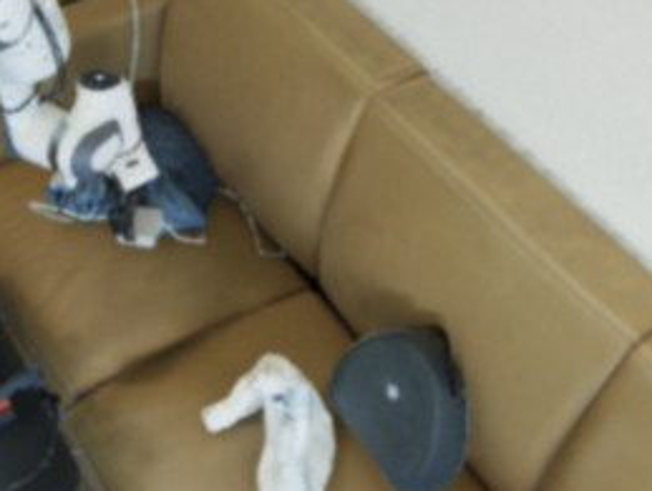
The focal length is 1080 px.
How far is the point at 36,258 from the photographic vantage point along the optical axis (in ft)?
6.678

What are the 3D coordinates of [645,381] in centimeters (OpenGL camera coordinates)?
(42.3, -17.9, -146.4)

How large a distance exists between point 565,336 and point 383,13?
2.225 feet

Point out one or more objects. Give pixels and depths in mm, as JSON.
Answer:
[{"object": "dark grey case", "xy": [416, 419], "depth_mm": 1676}]

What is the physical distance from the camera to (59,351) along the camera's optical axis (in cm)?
192.0

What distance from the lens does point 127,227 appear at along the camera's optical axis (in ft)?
6.084

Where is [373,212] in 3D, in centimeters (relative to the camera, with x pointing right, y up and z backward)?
(7.8, 5.5, -178.3)

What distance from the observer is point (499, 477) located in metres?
1.763

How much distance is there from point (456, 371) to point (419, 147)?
1.160 feet

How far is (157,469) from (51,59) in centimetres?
69.8

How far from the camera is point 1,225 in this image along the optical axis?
2.095 metres

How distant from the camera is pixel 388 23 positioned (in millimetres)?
1893

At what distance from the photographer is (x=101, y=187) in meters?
2.008

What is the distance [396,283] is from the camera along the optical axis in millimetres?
1773
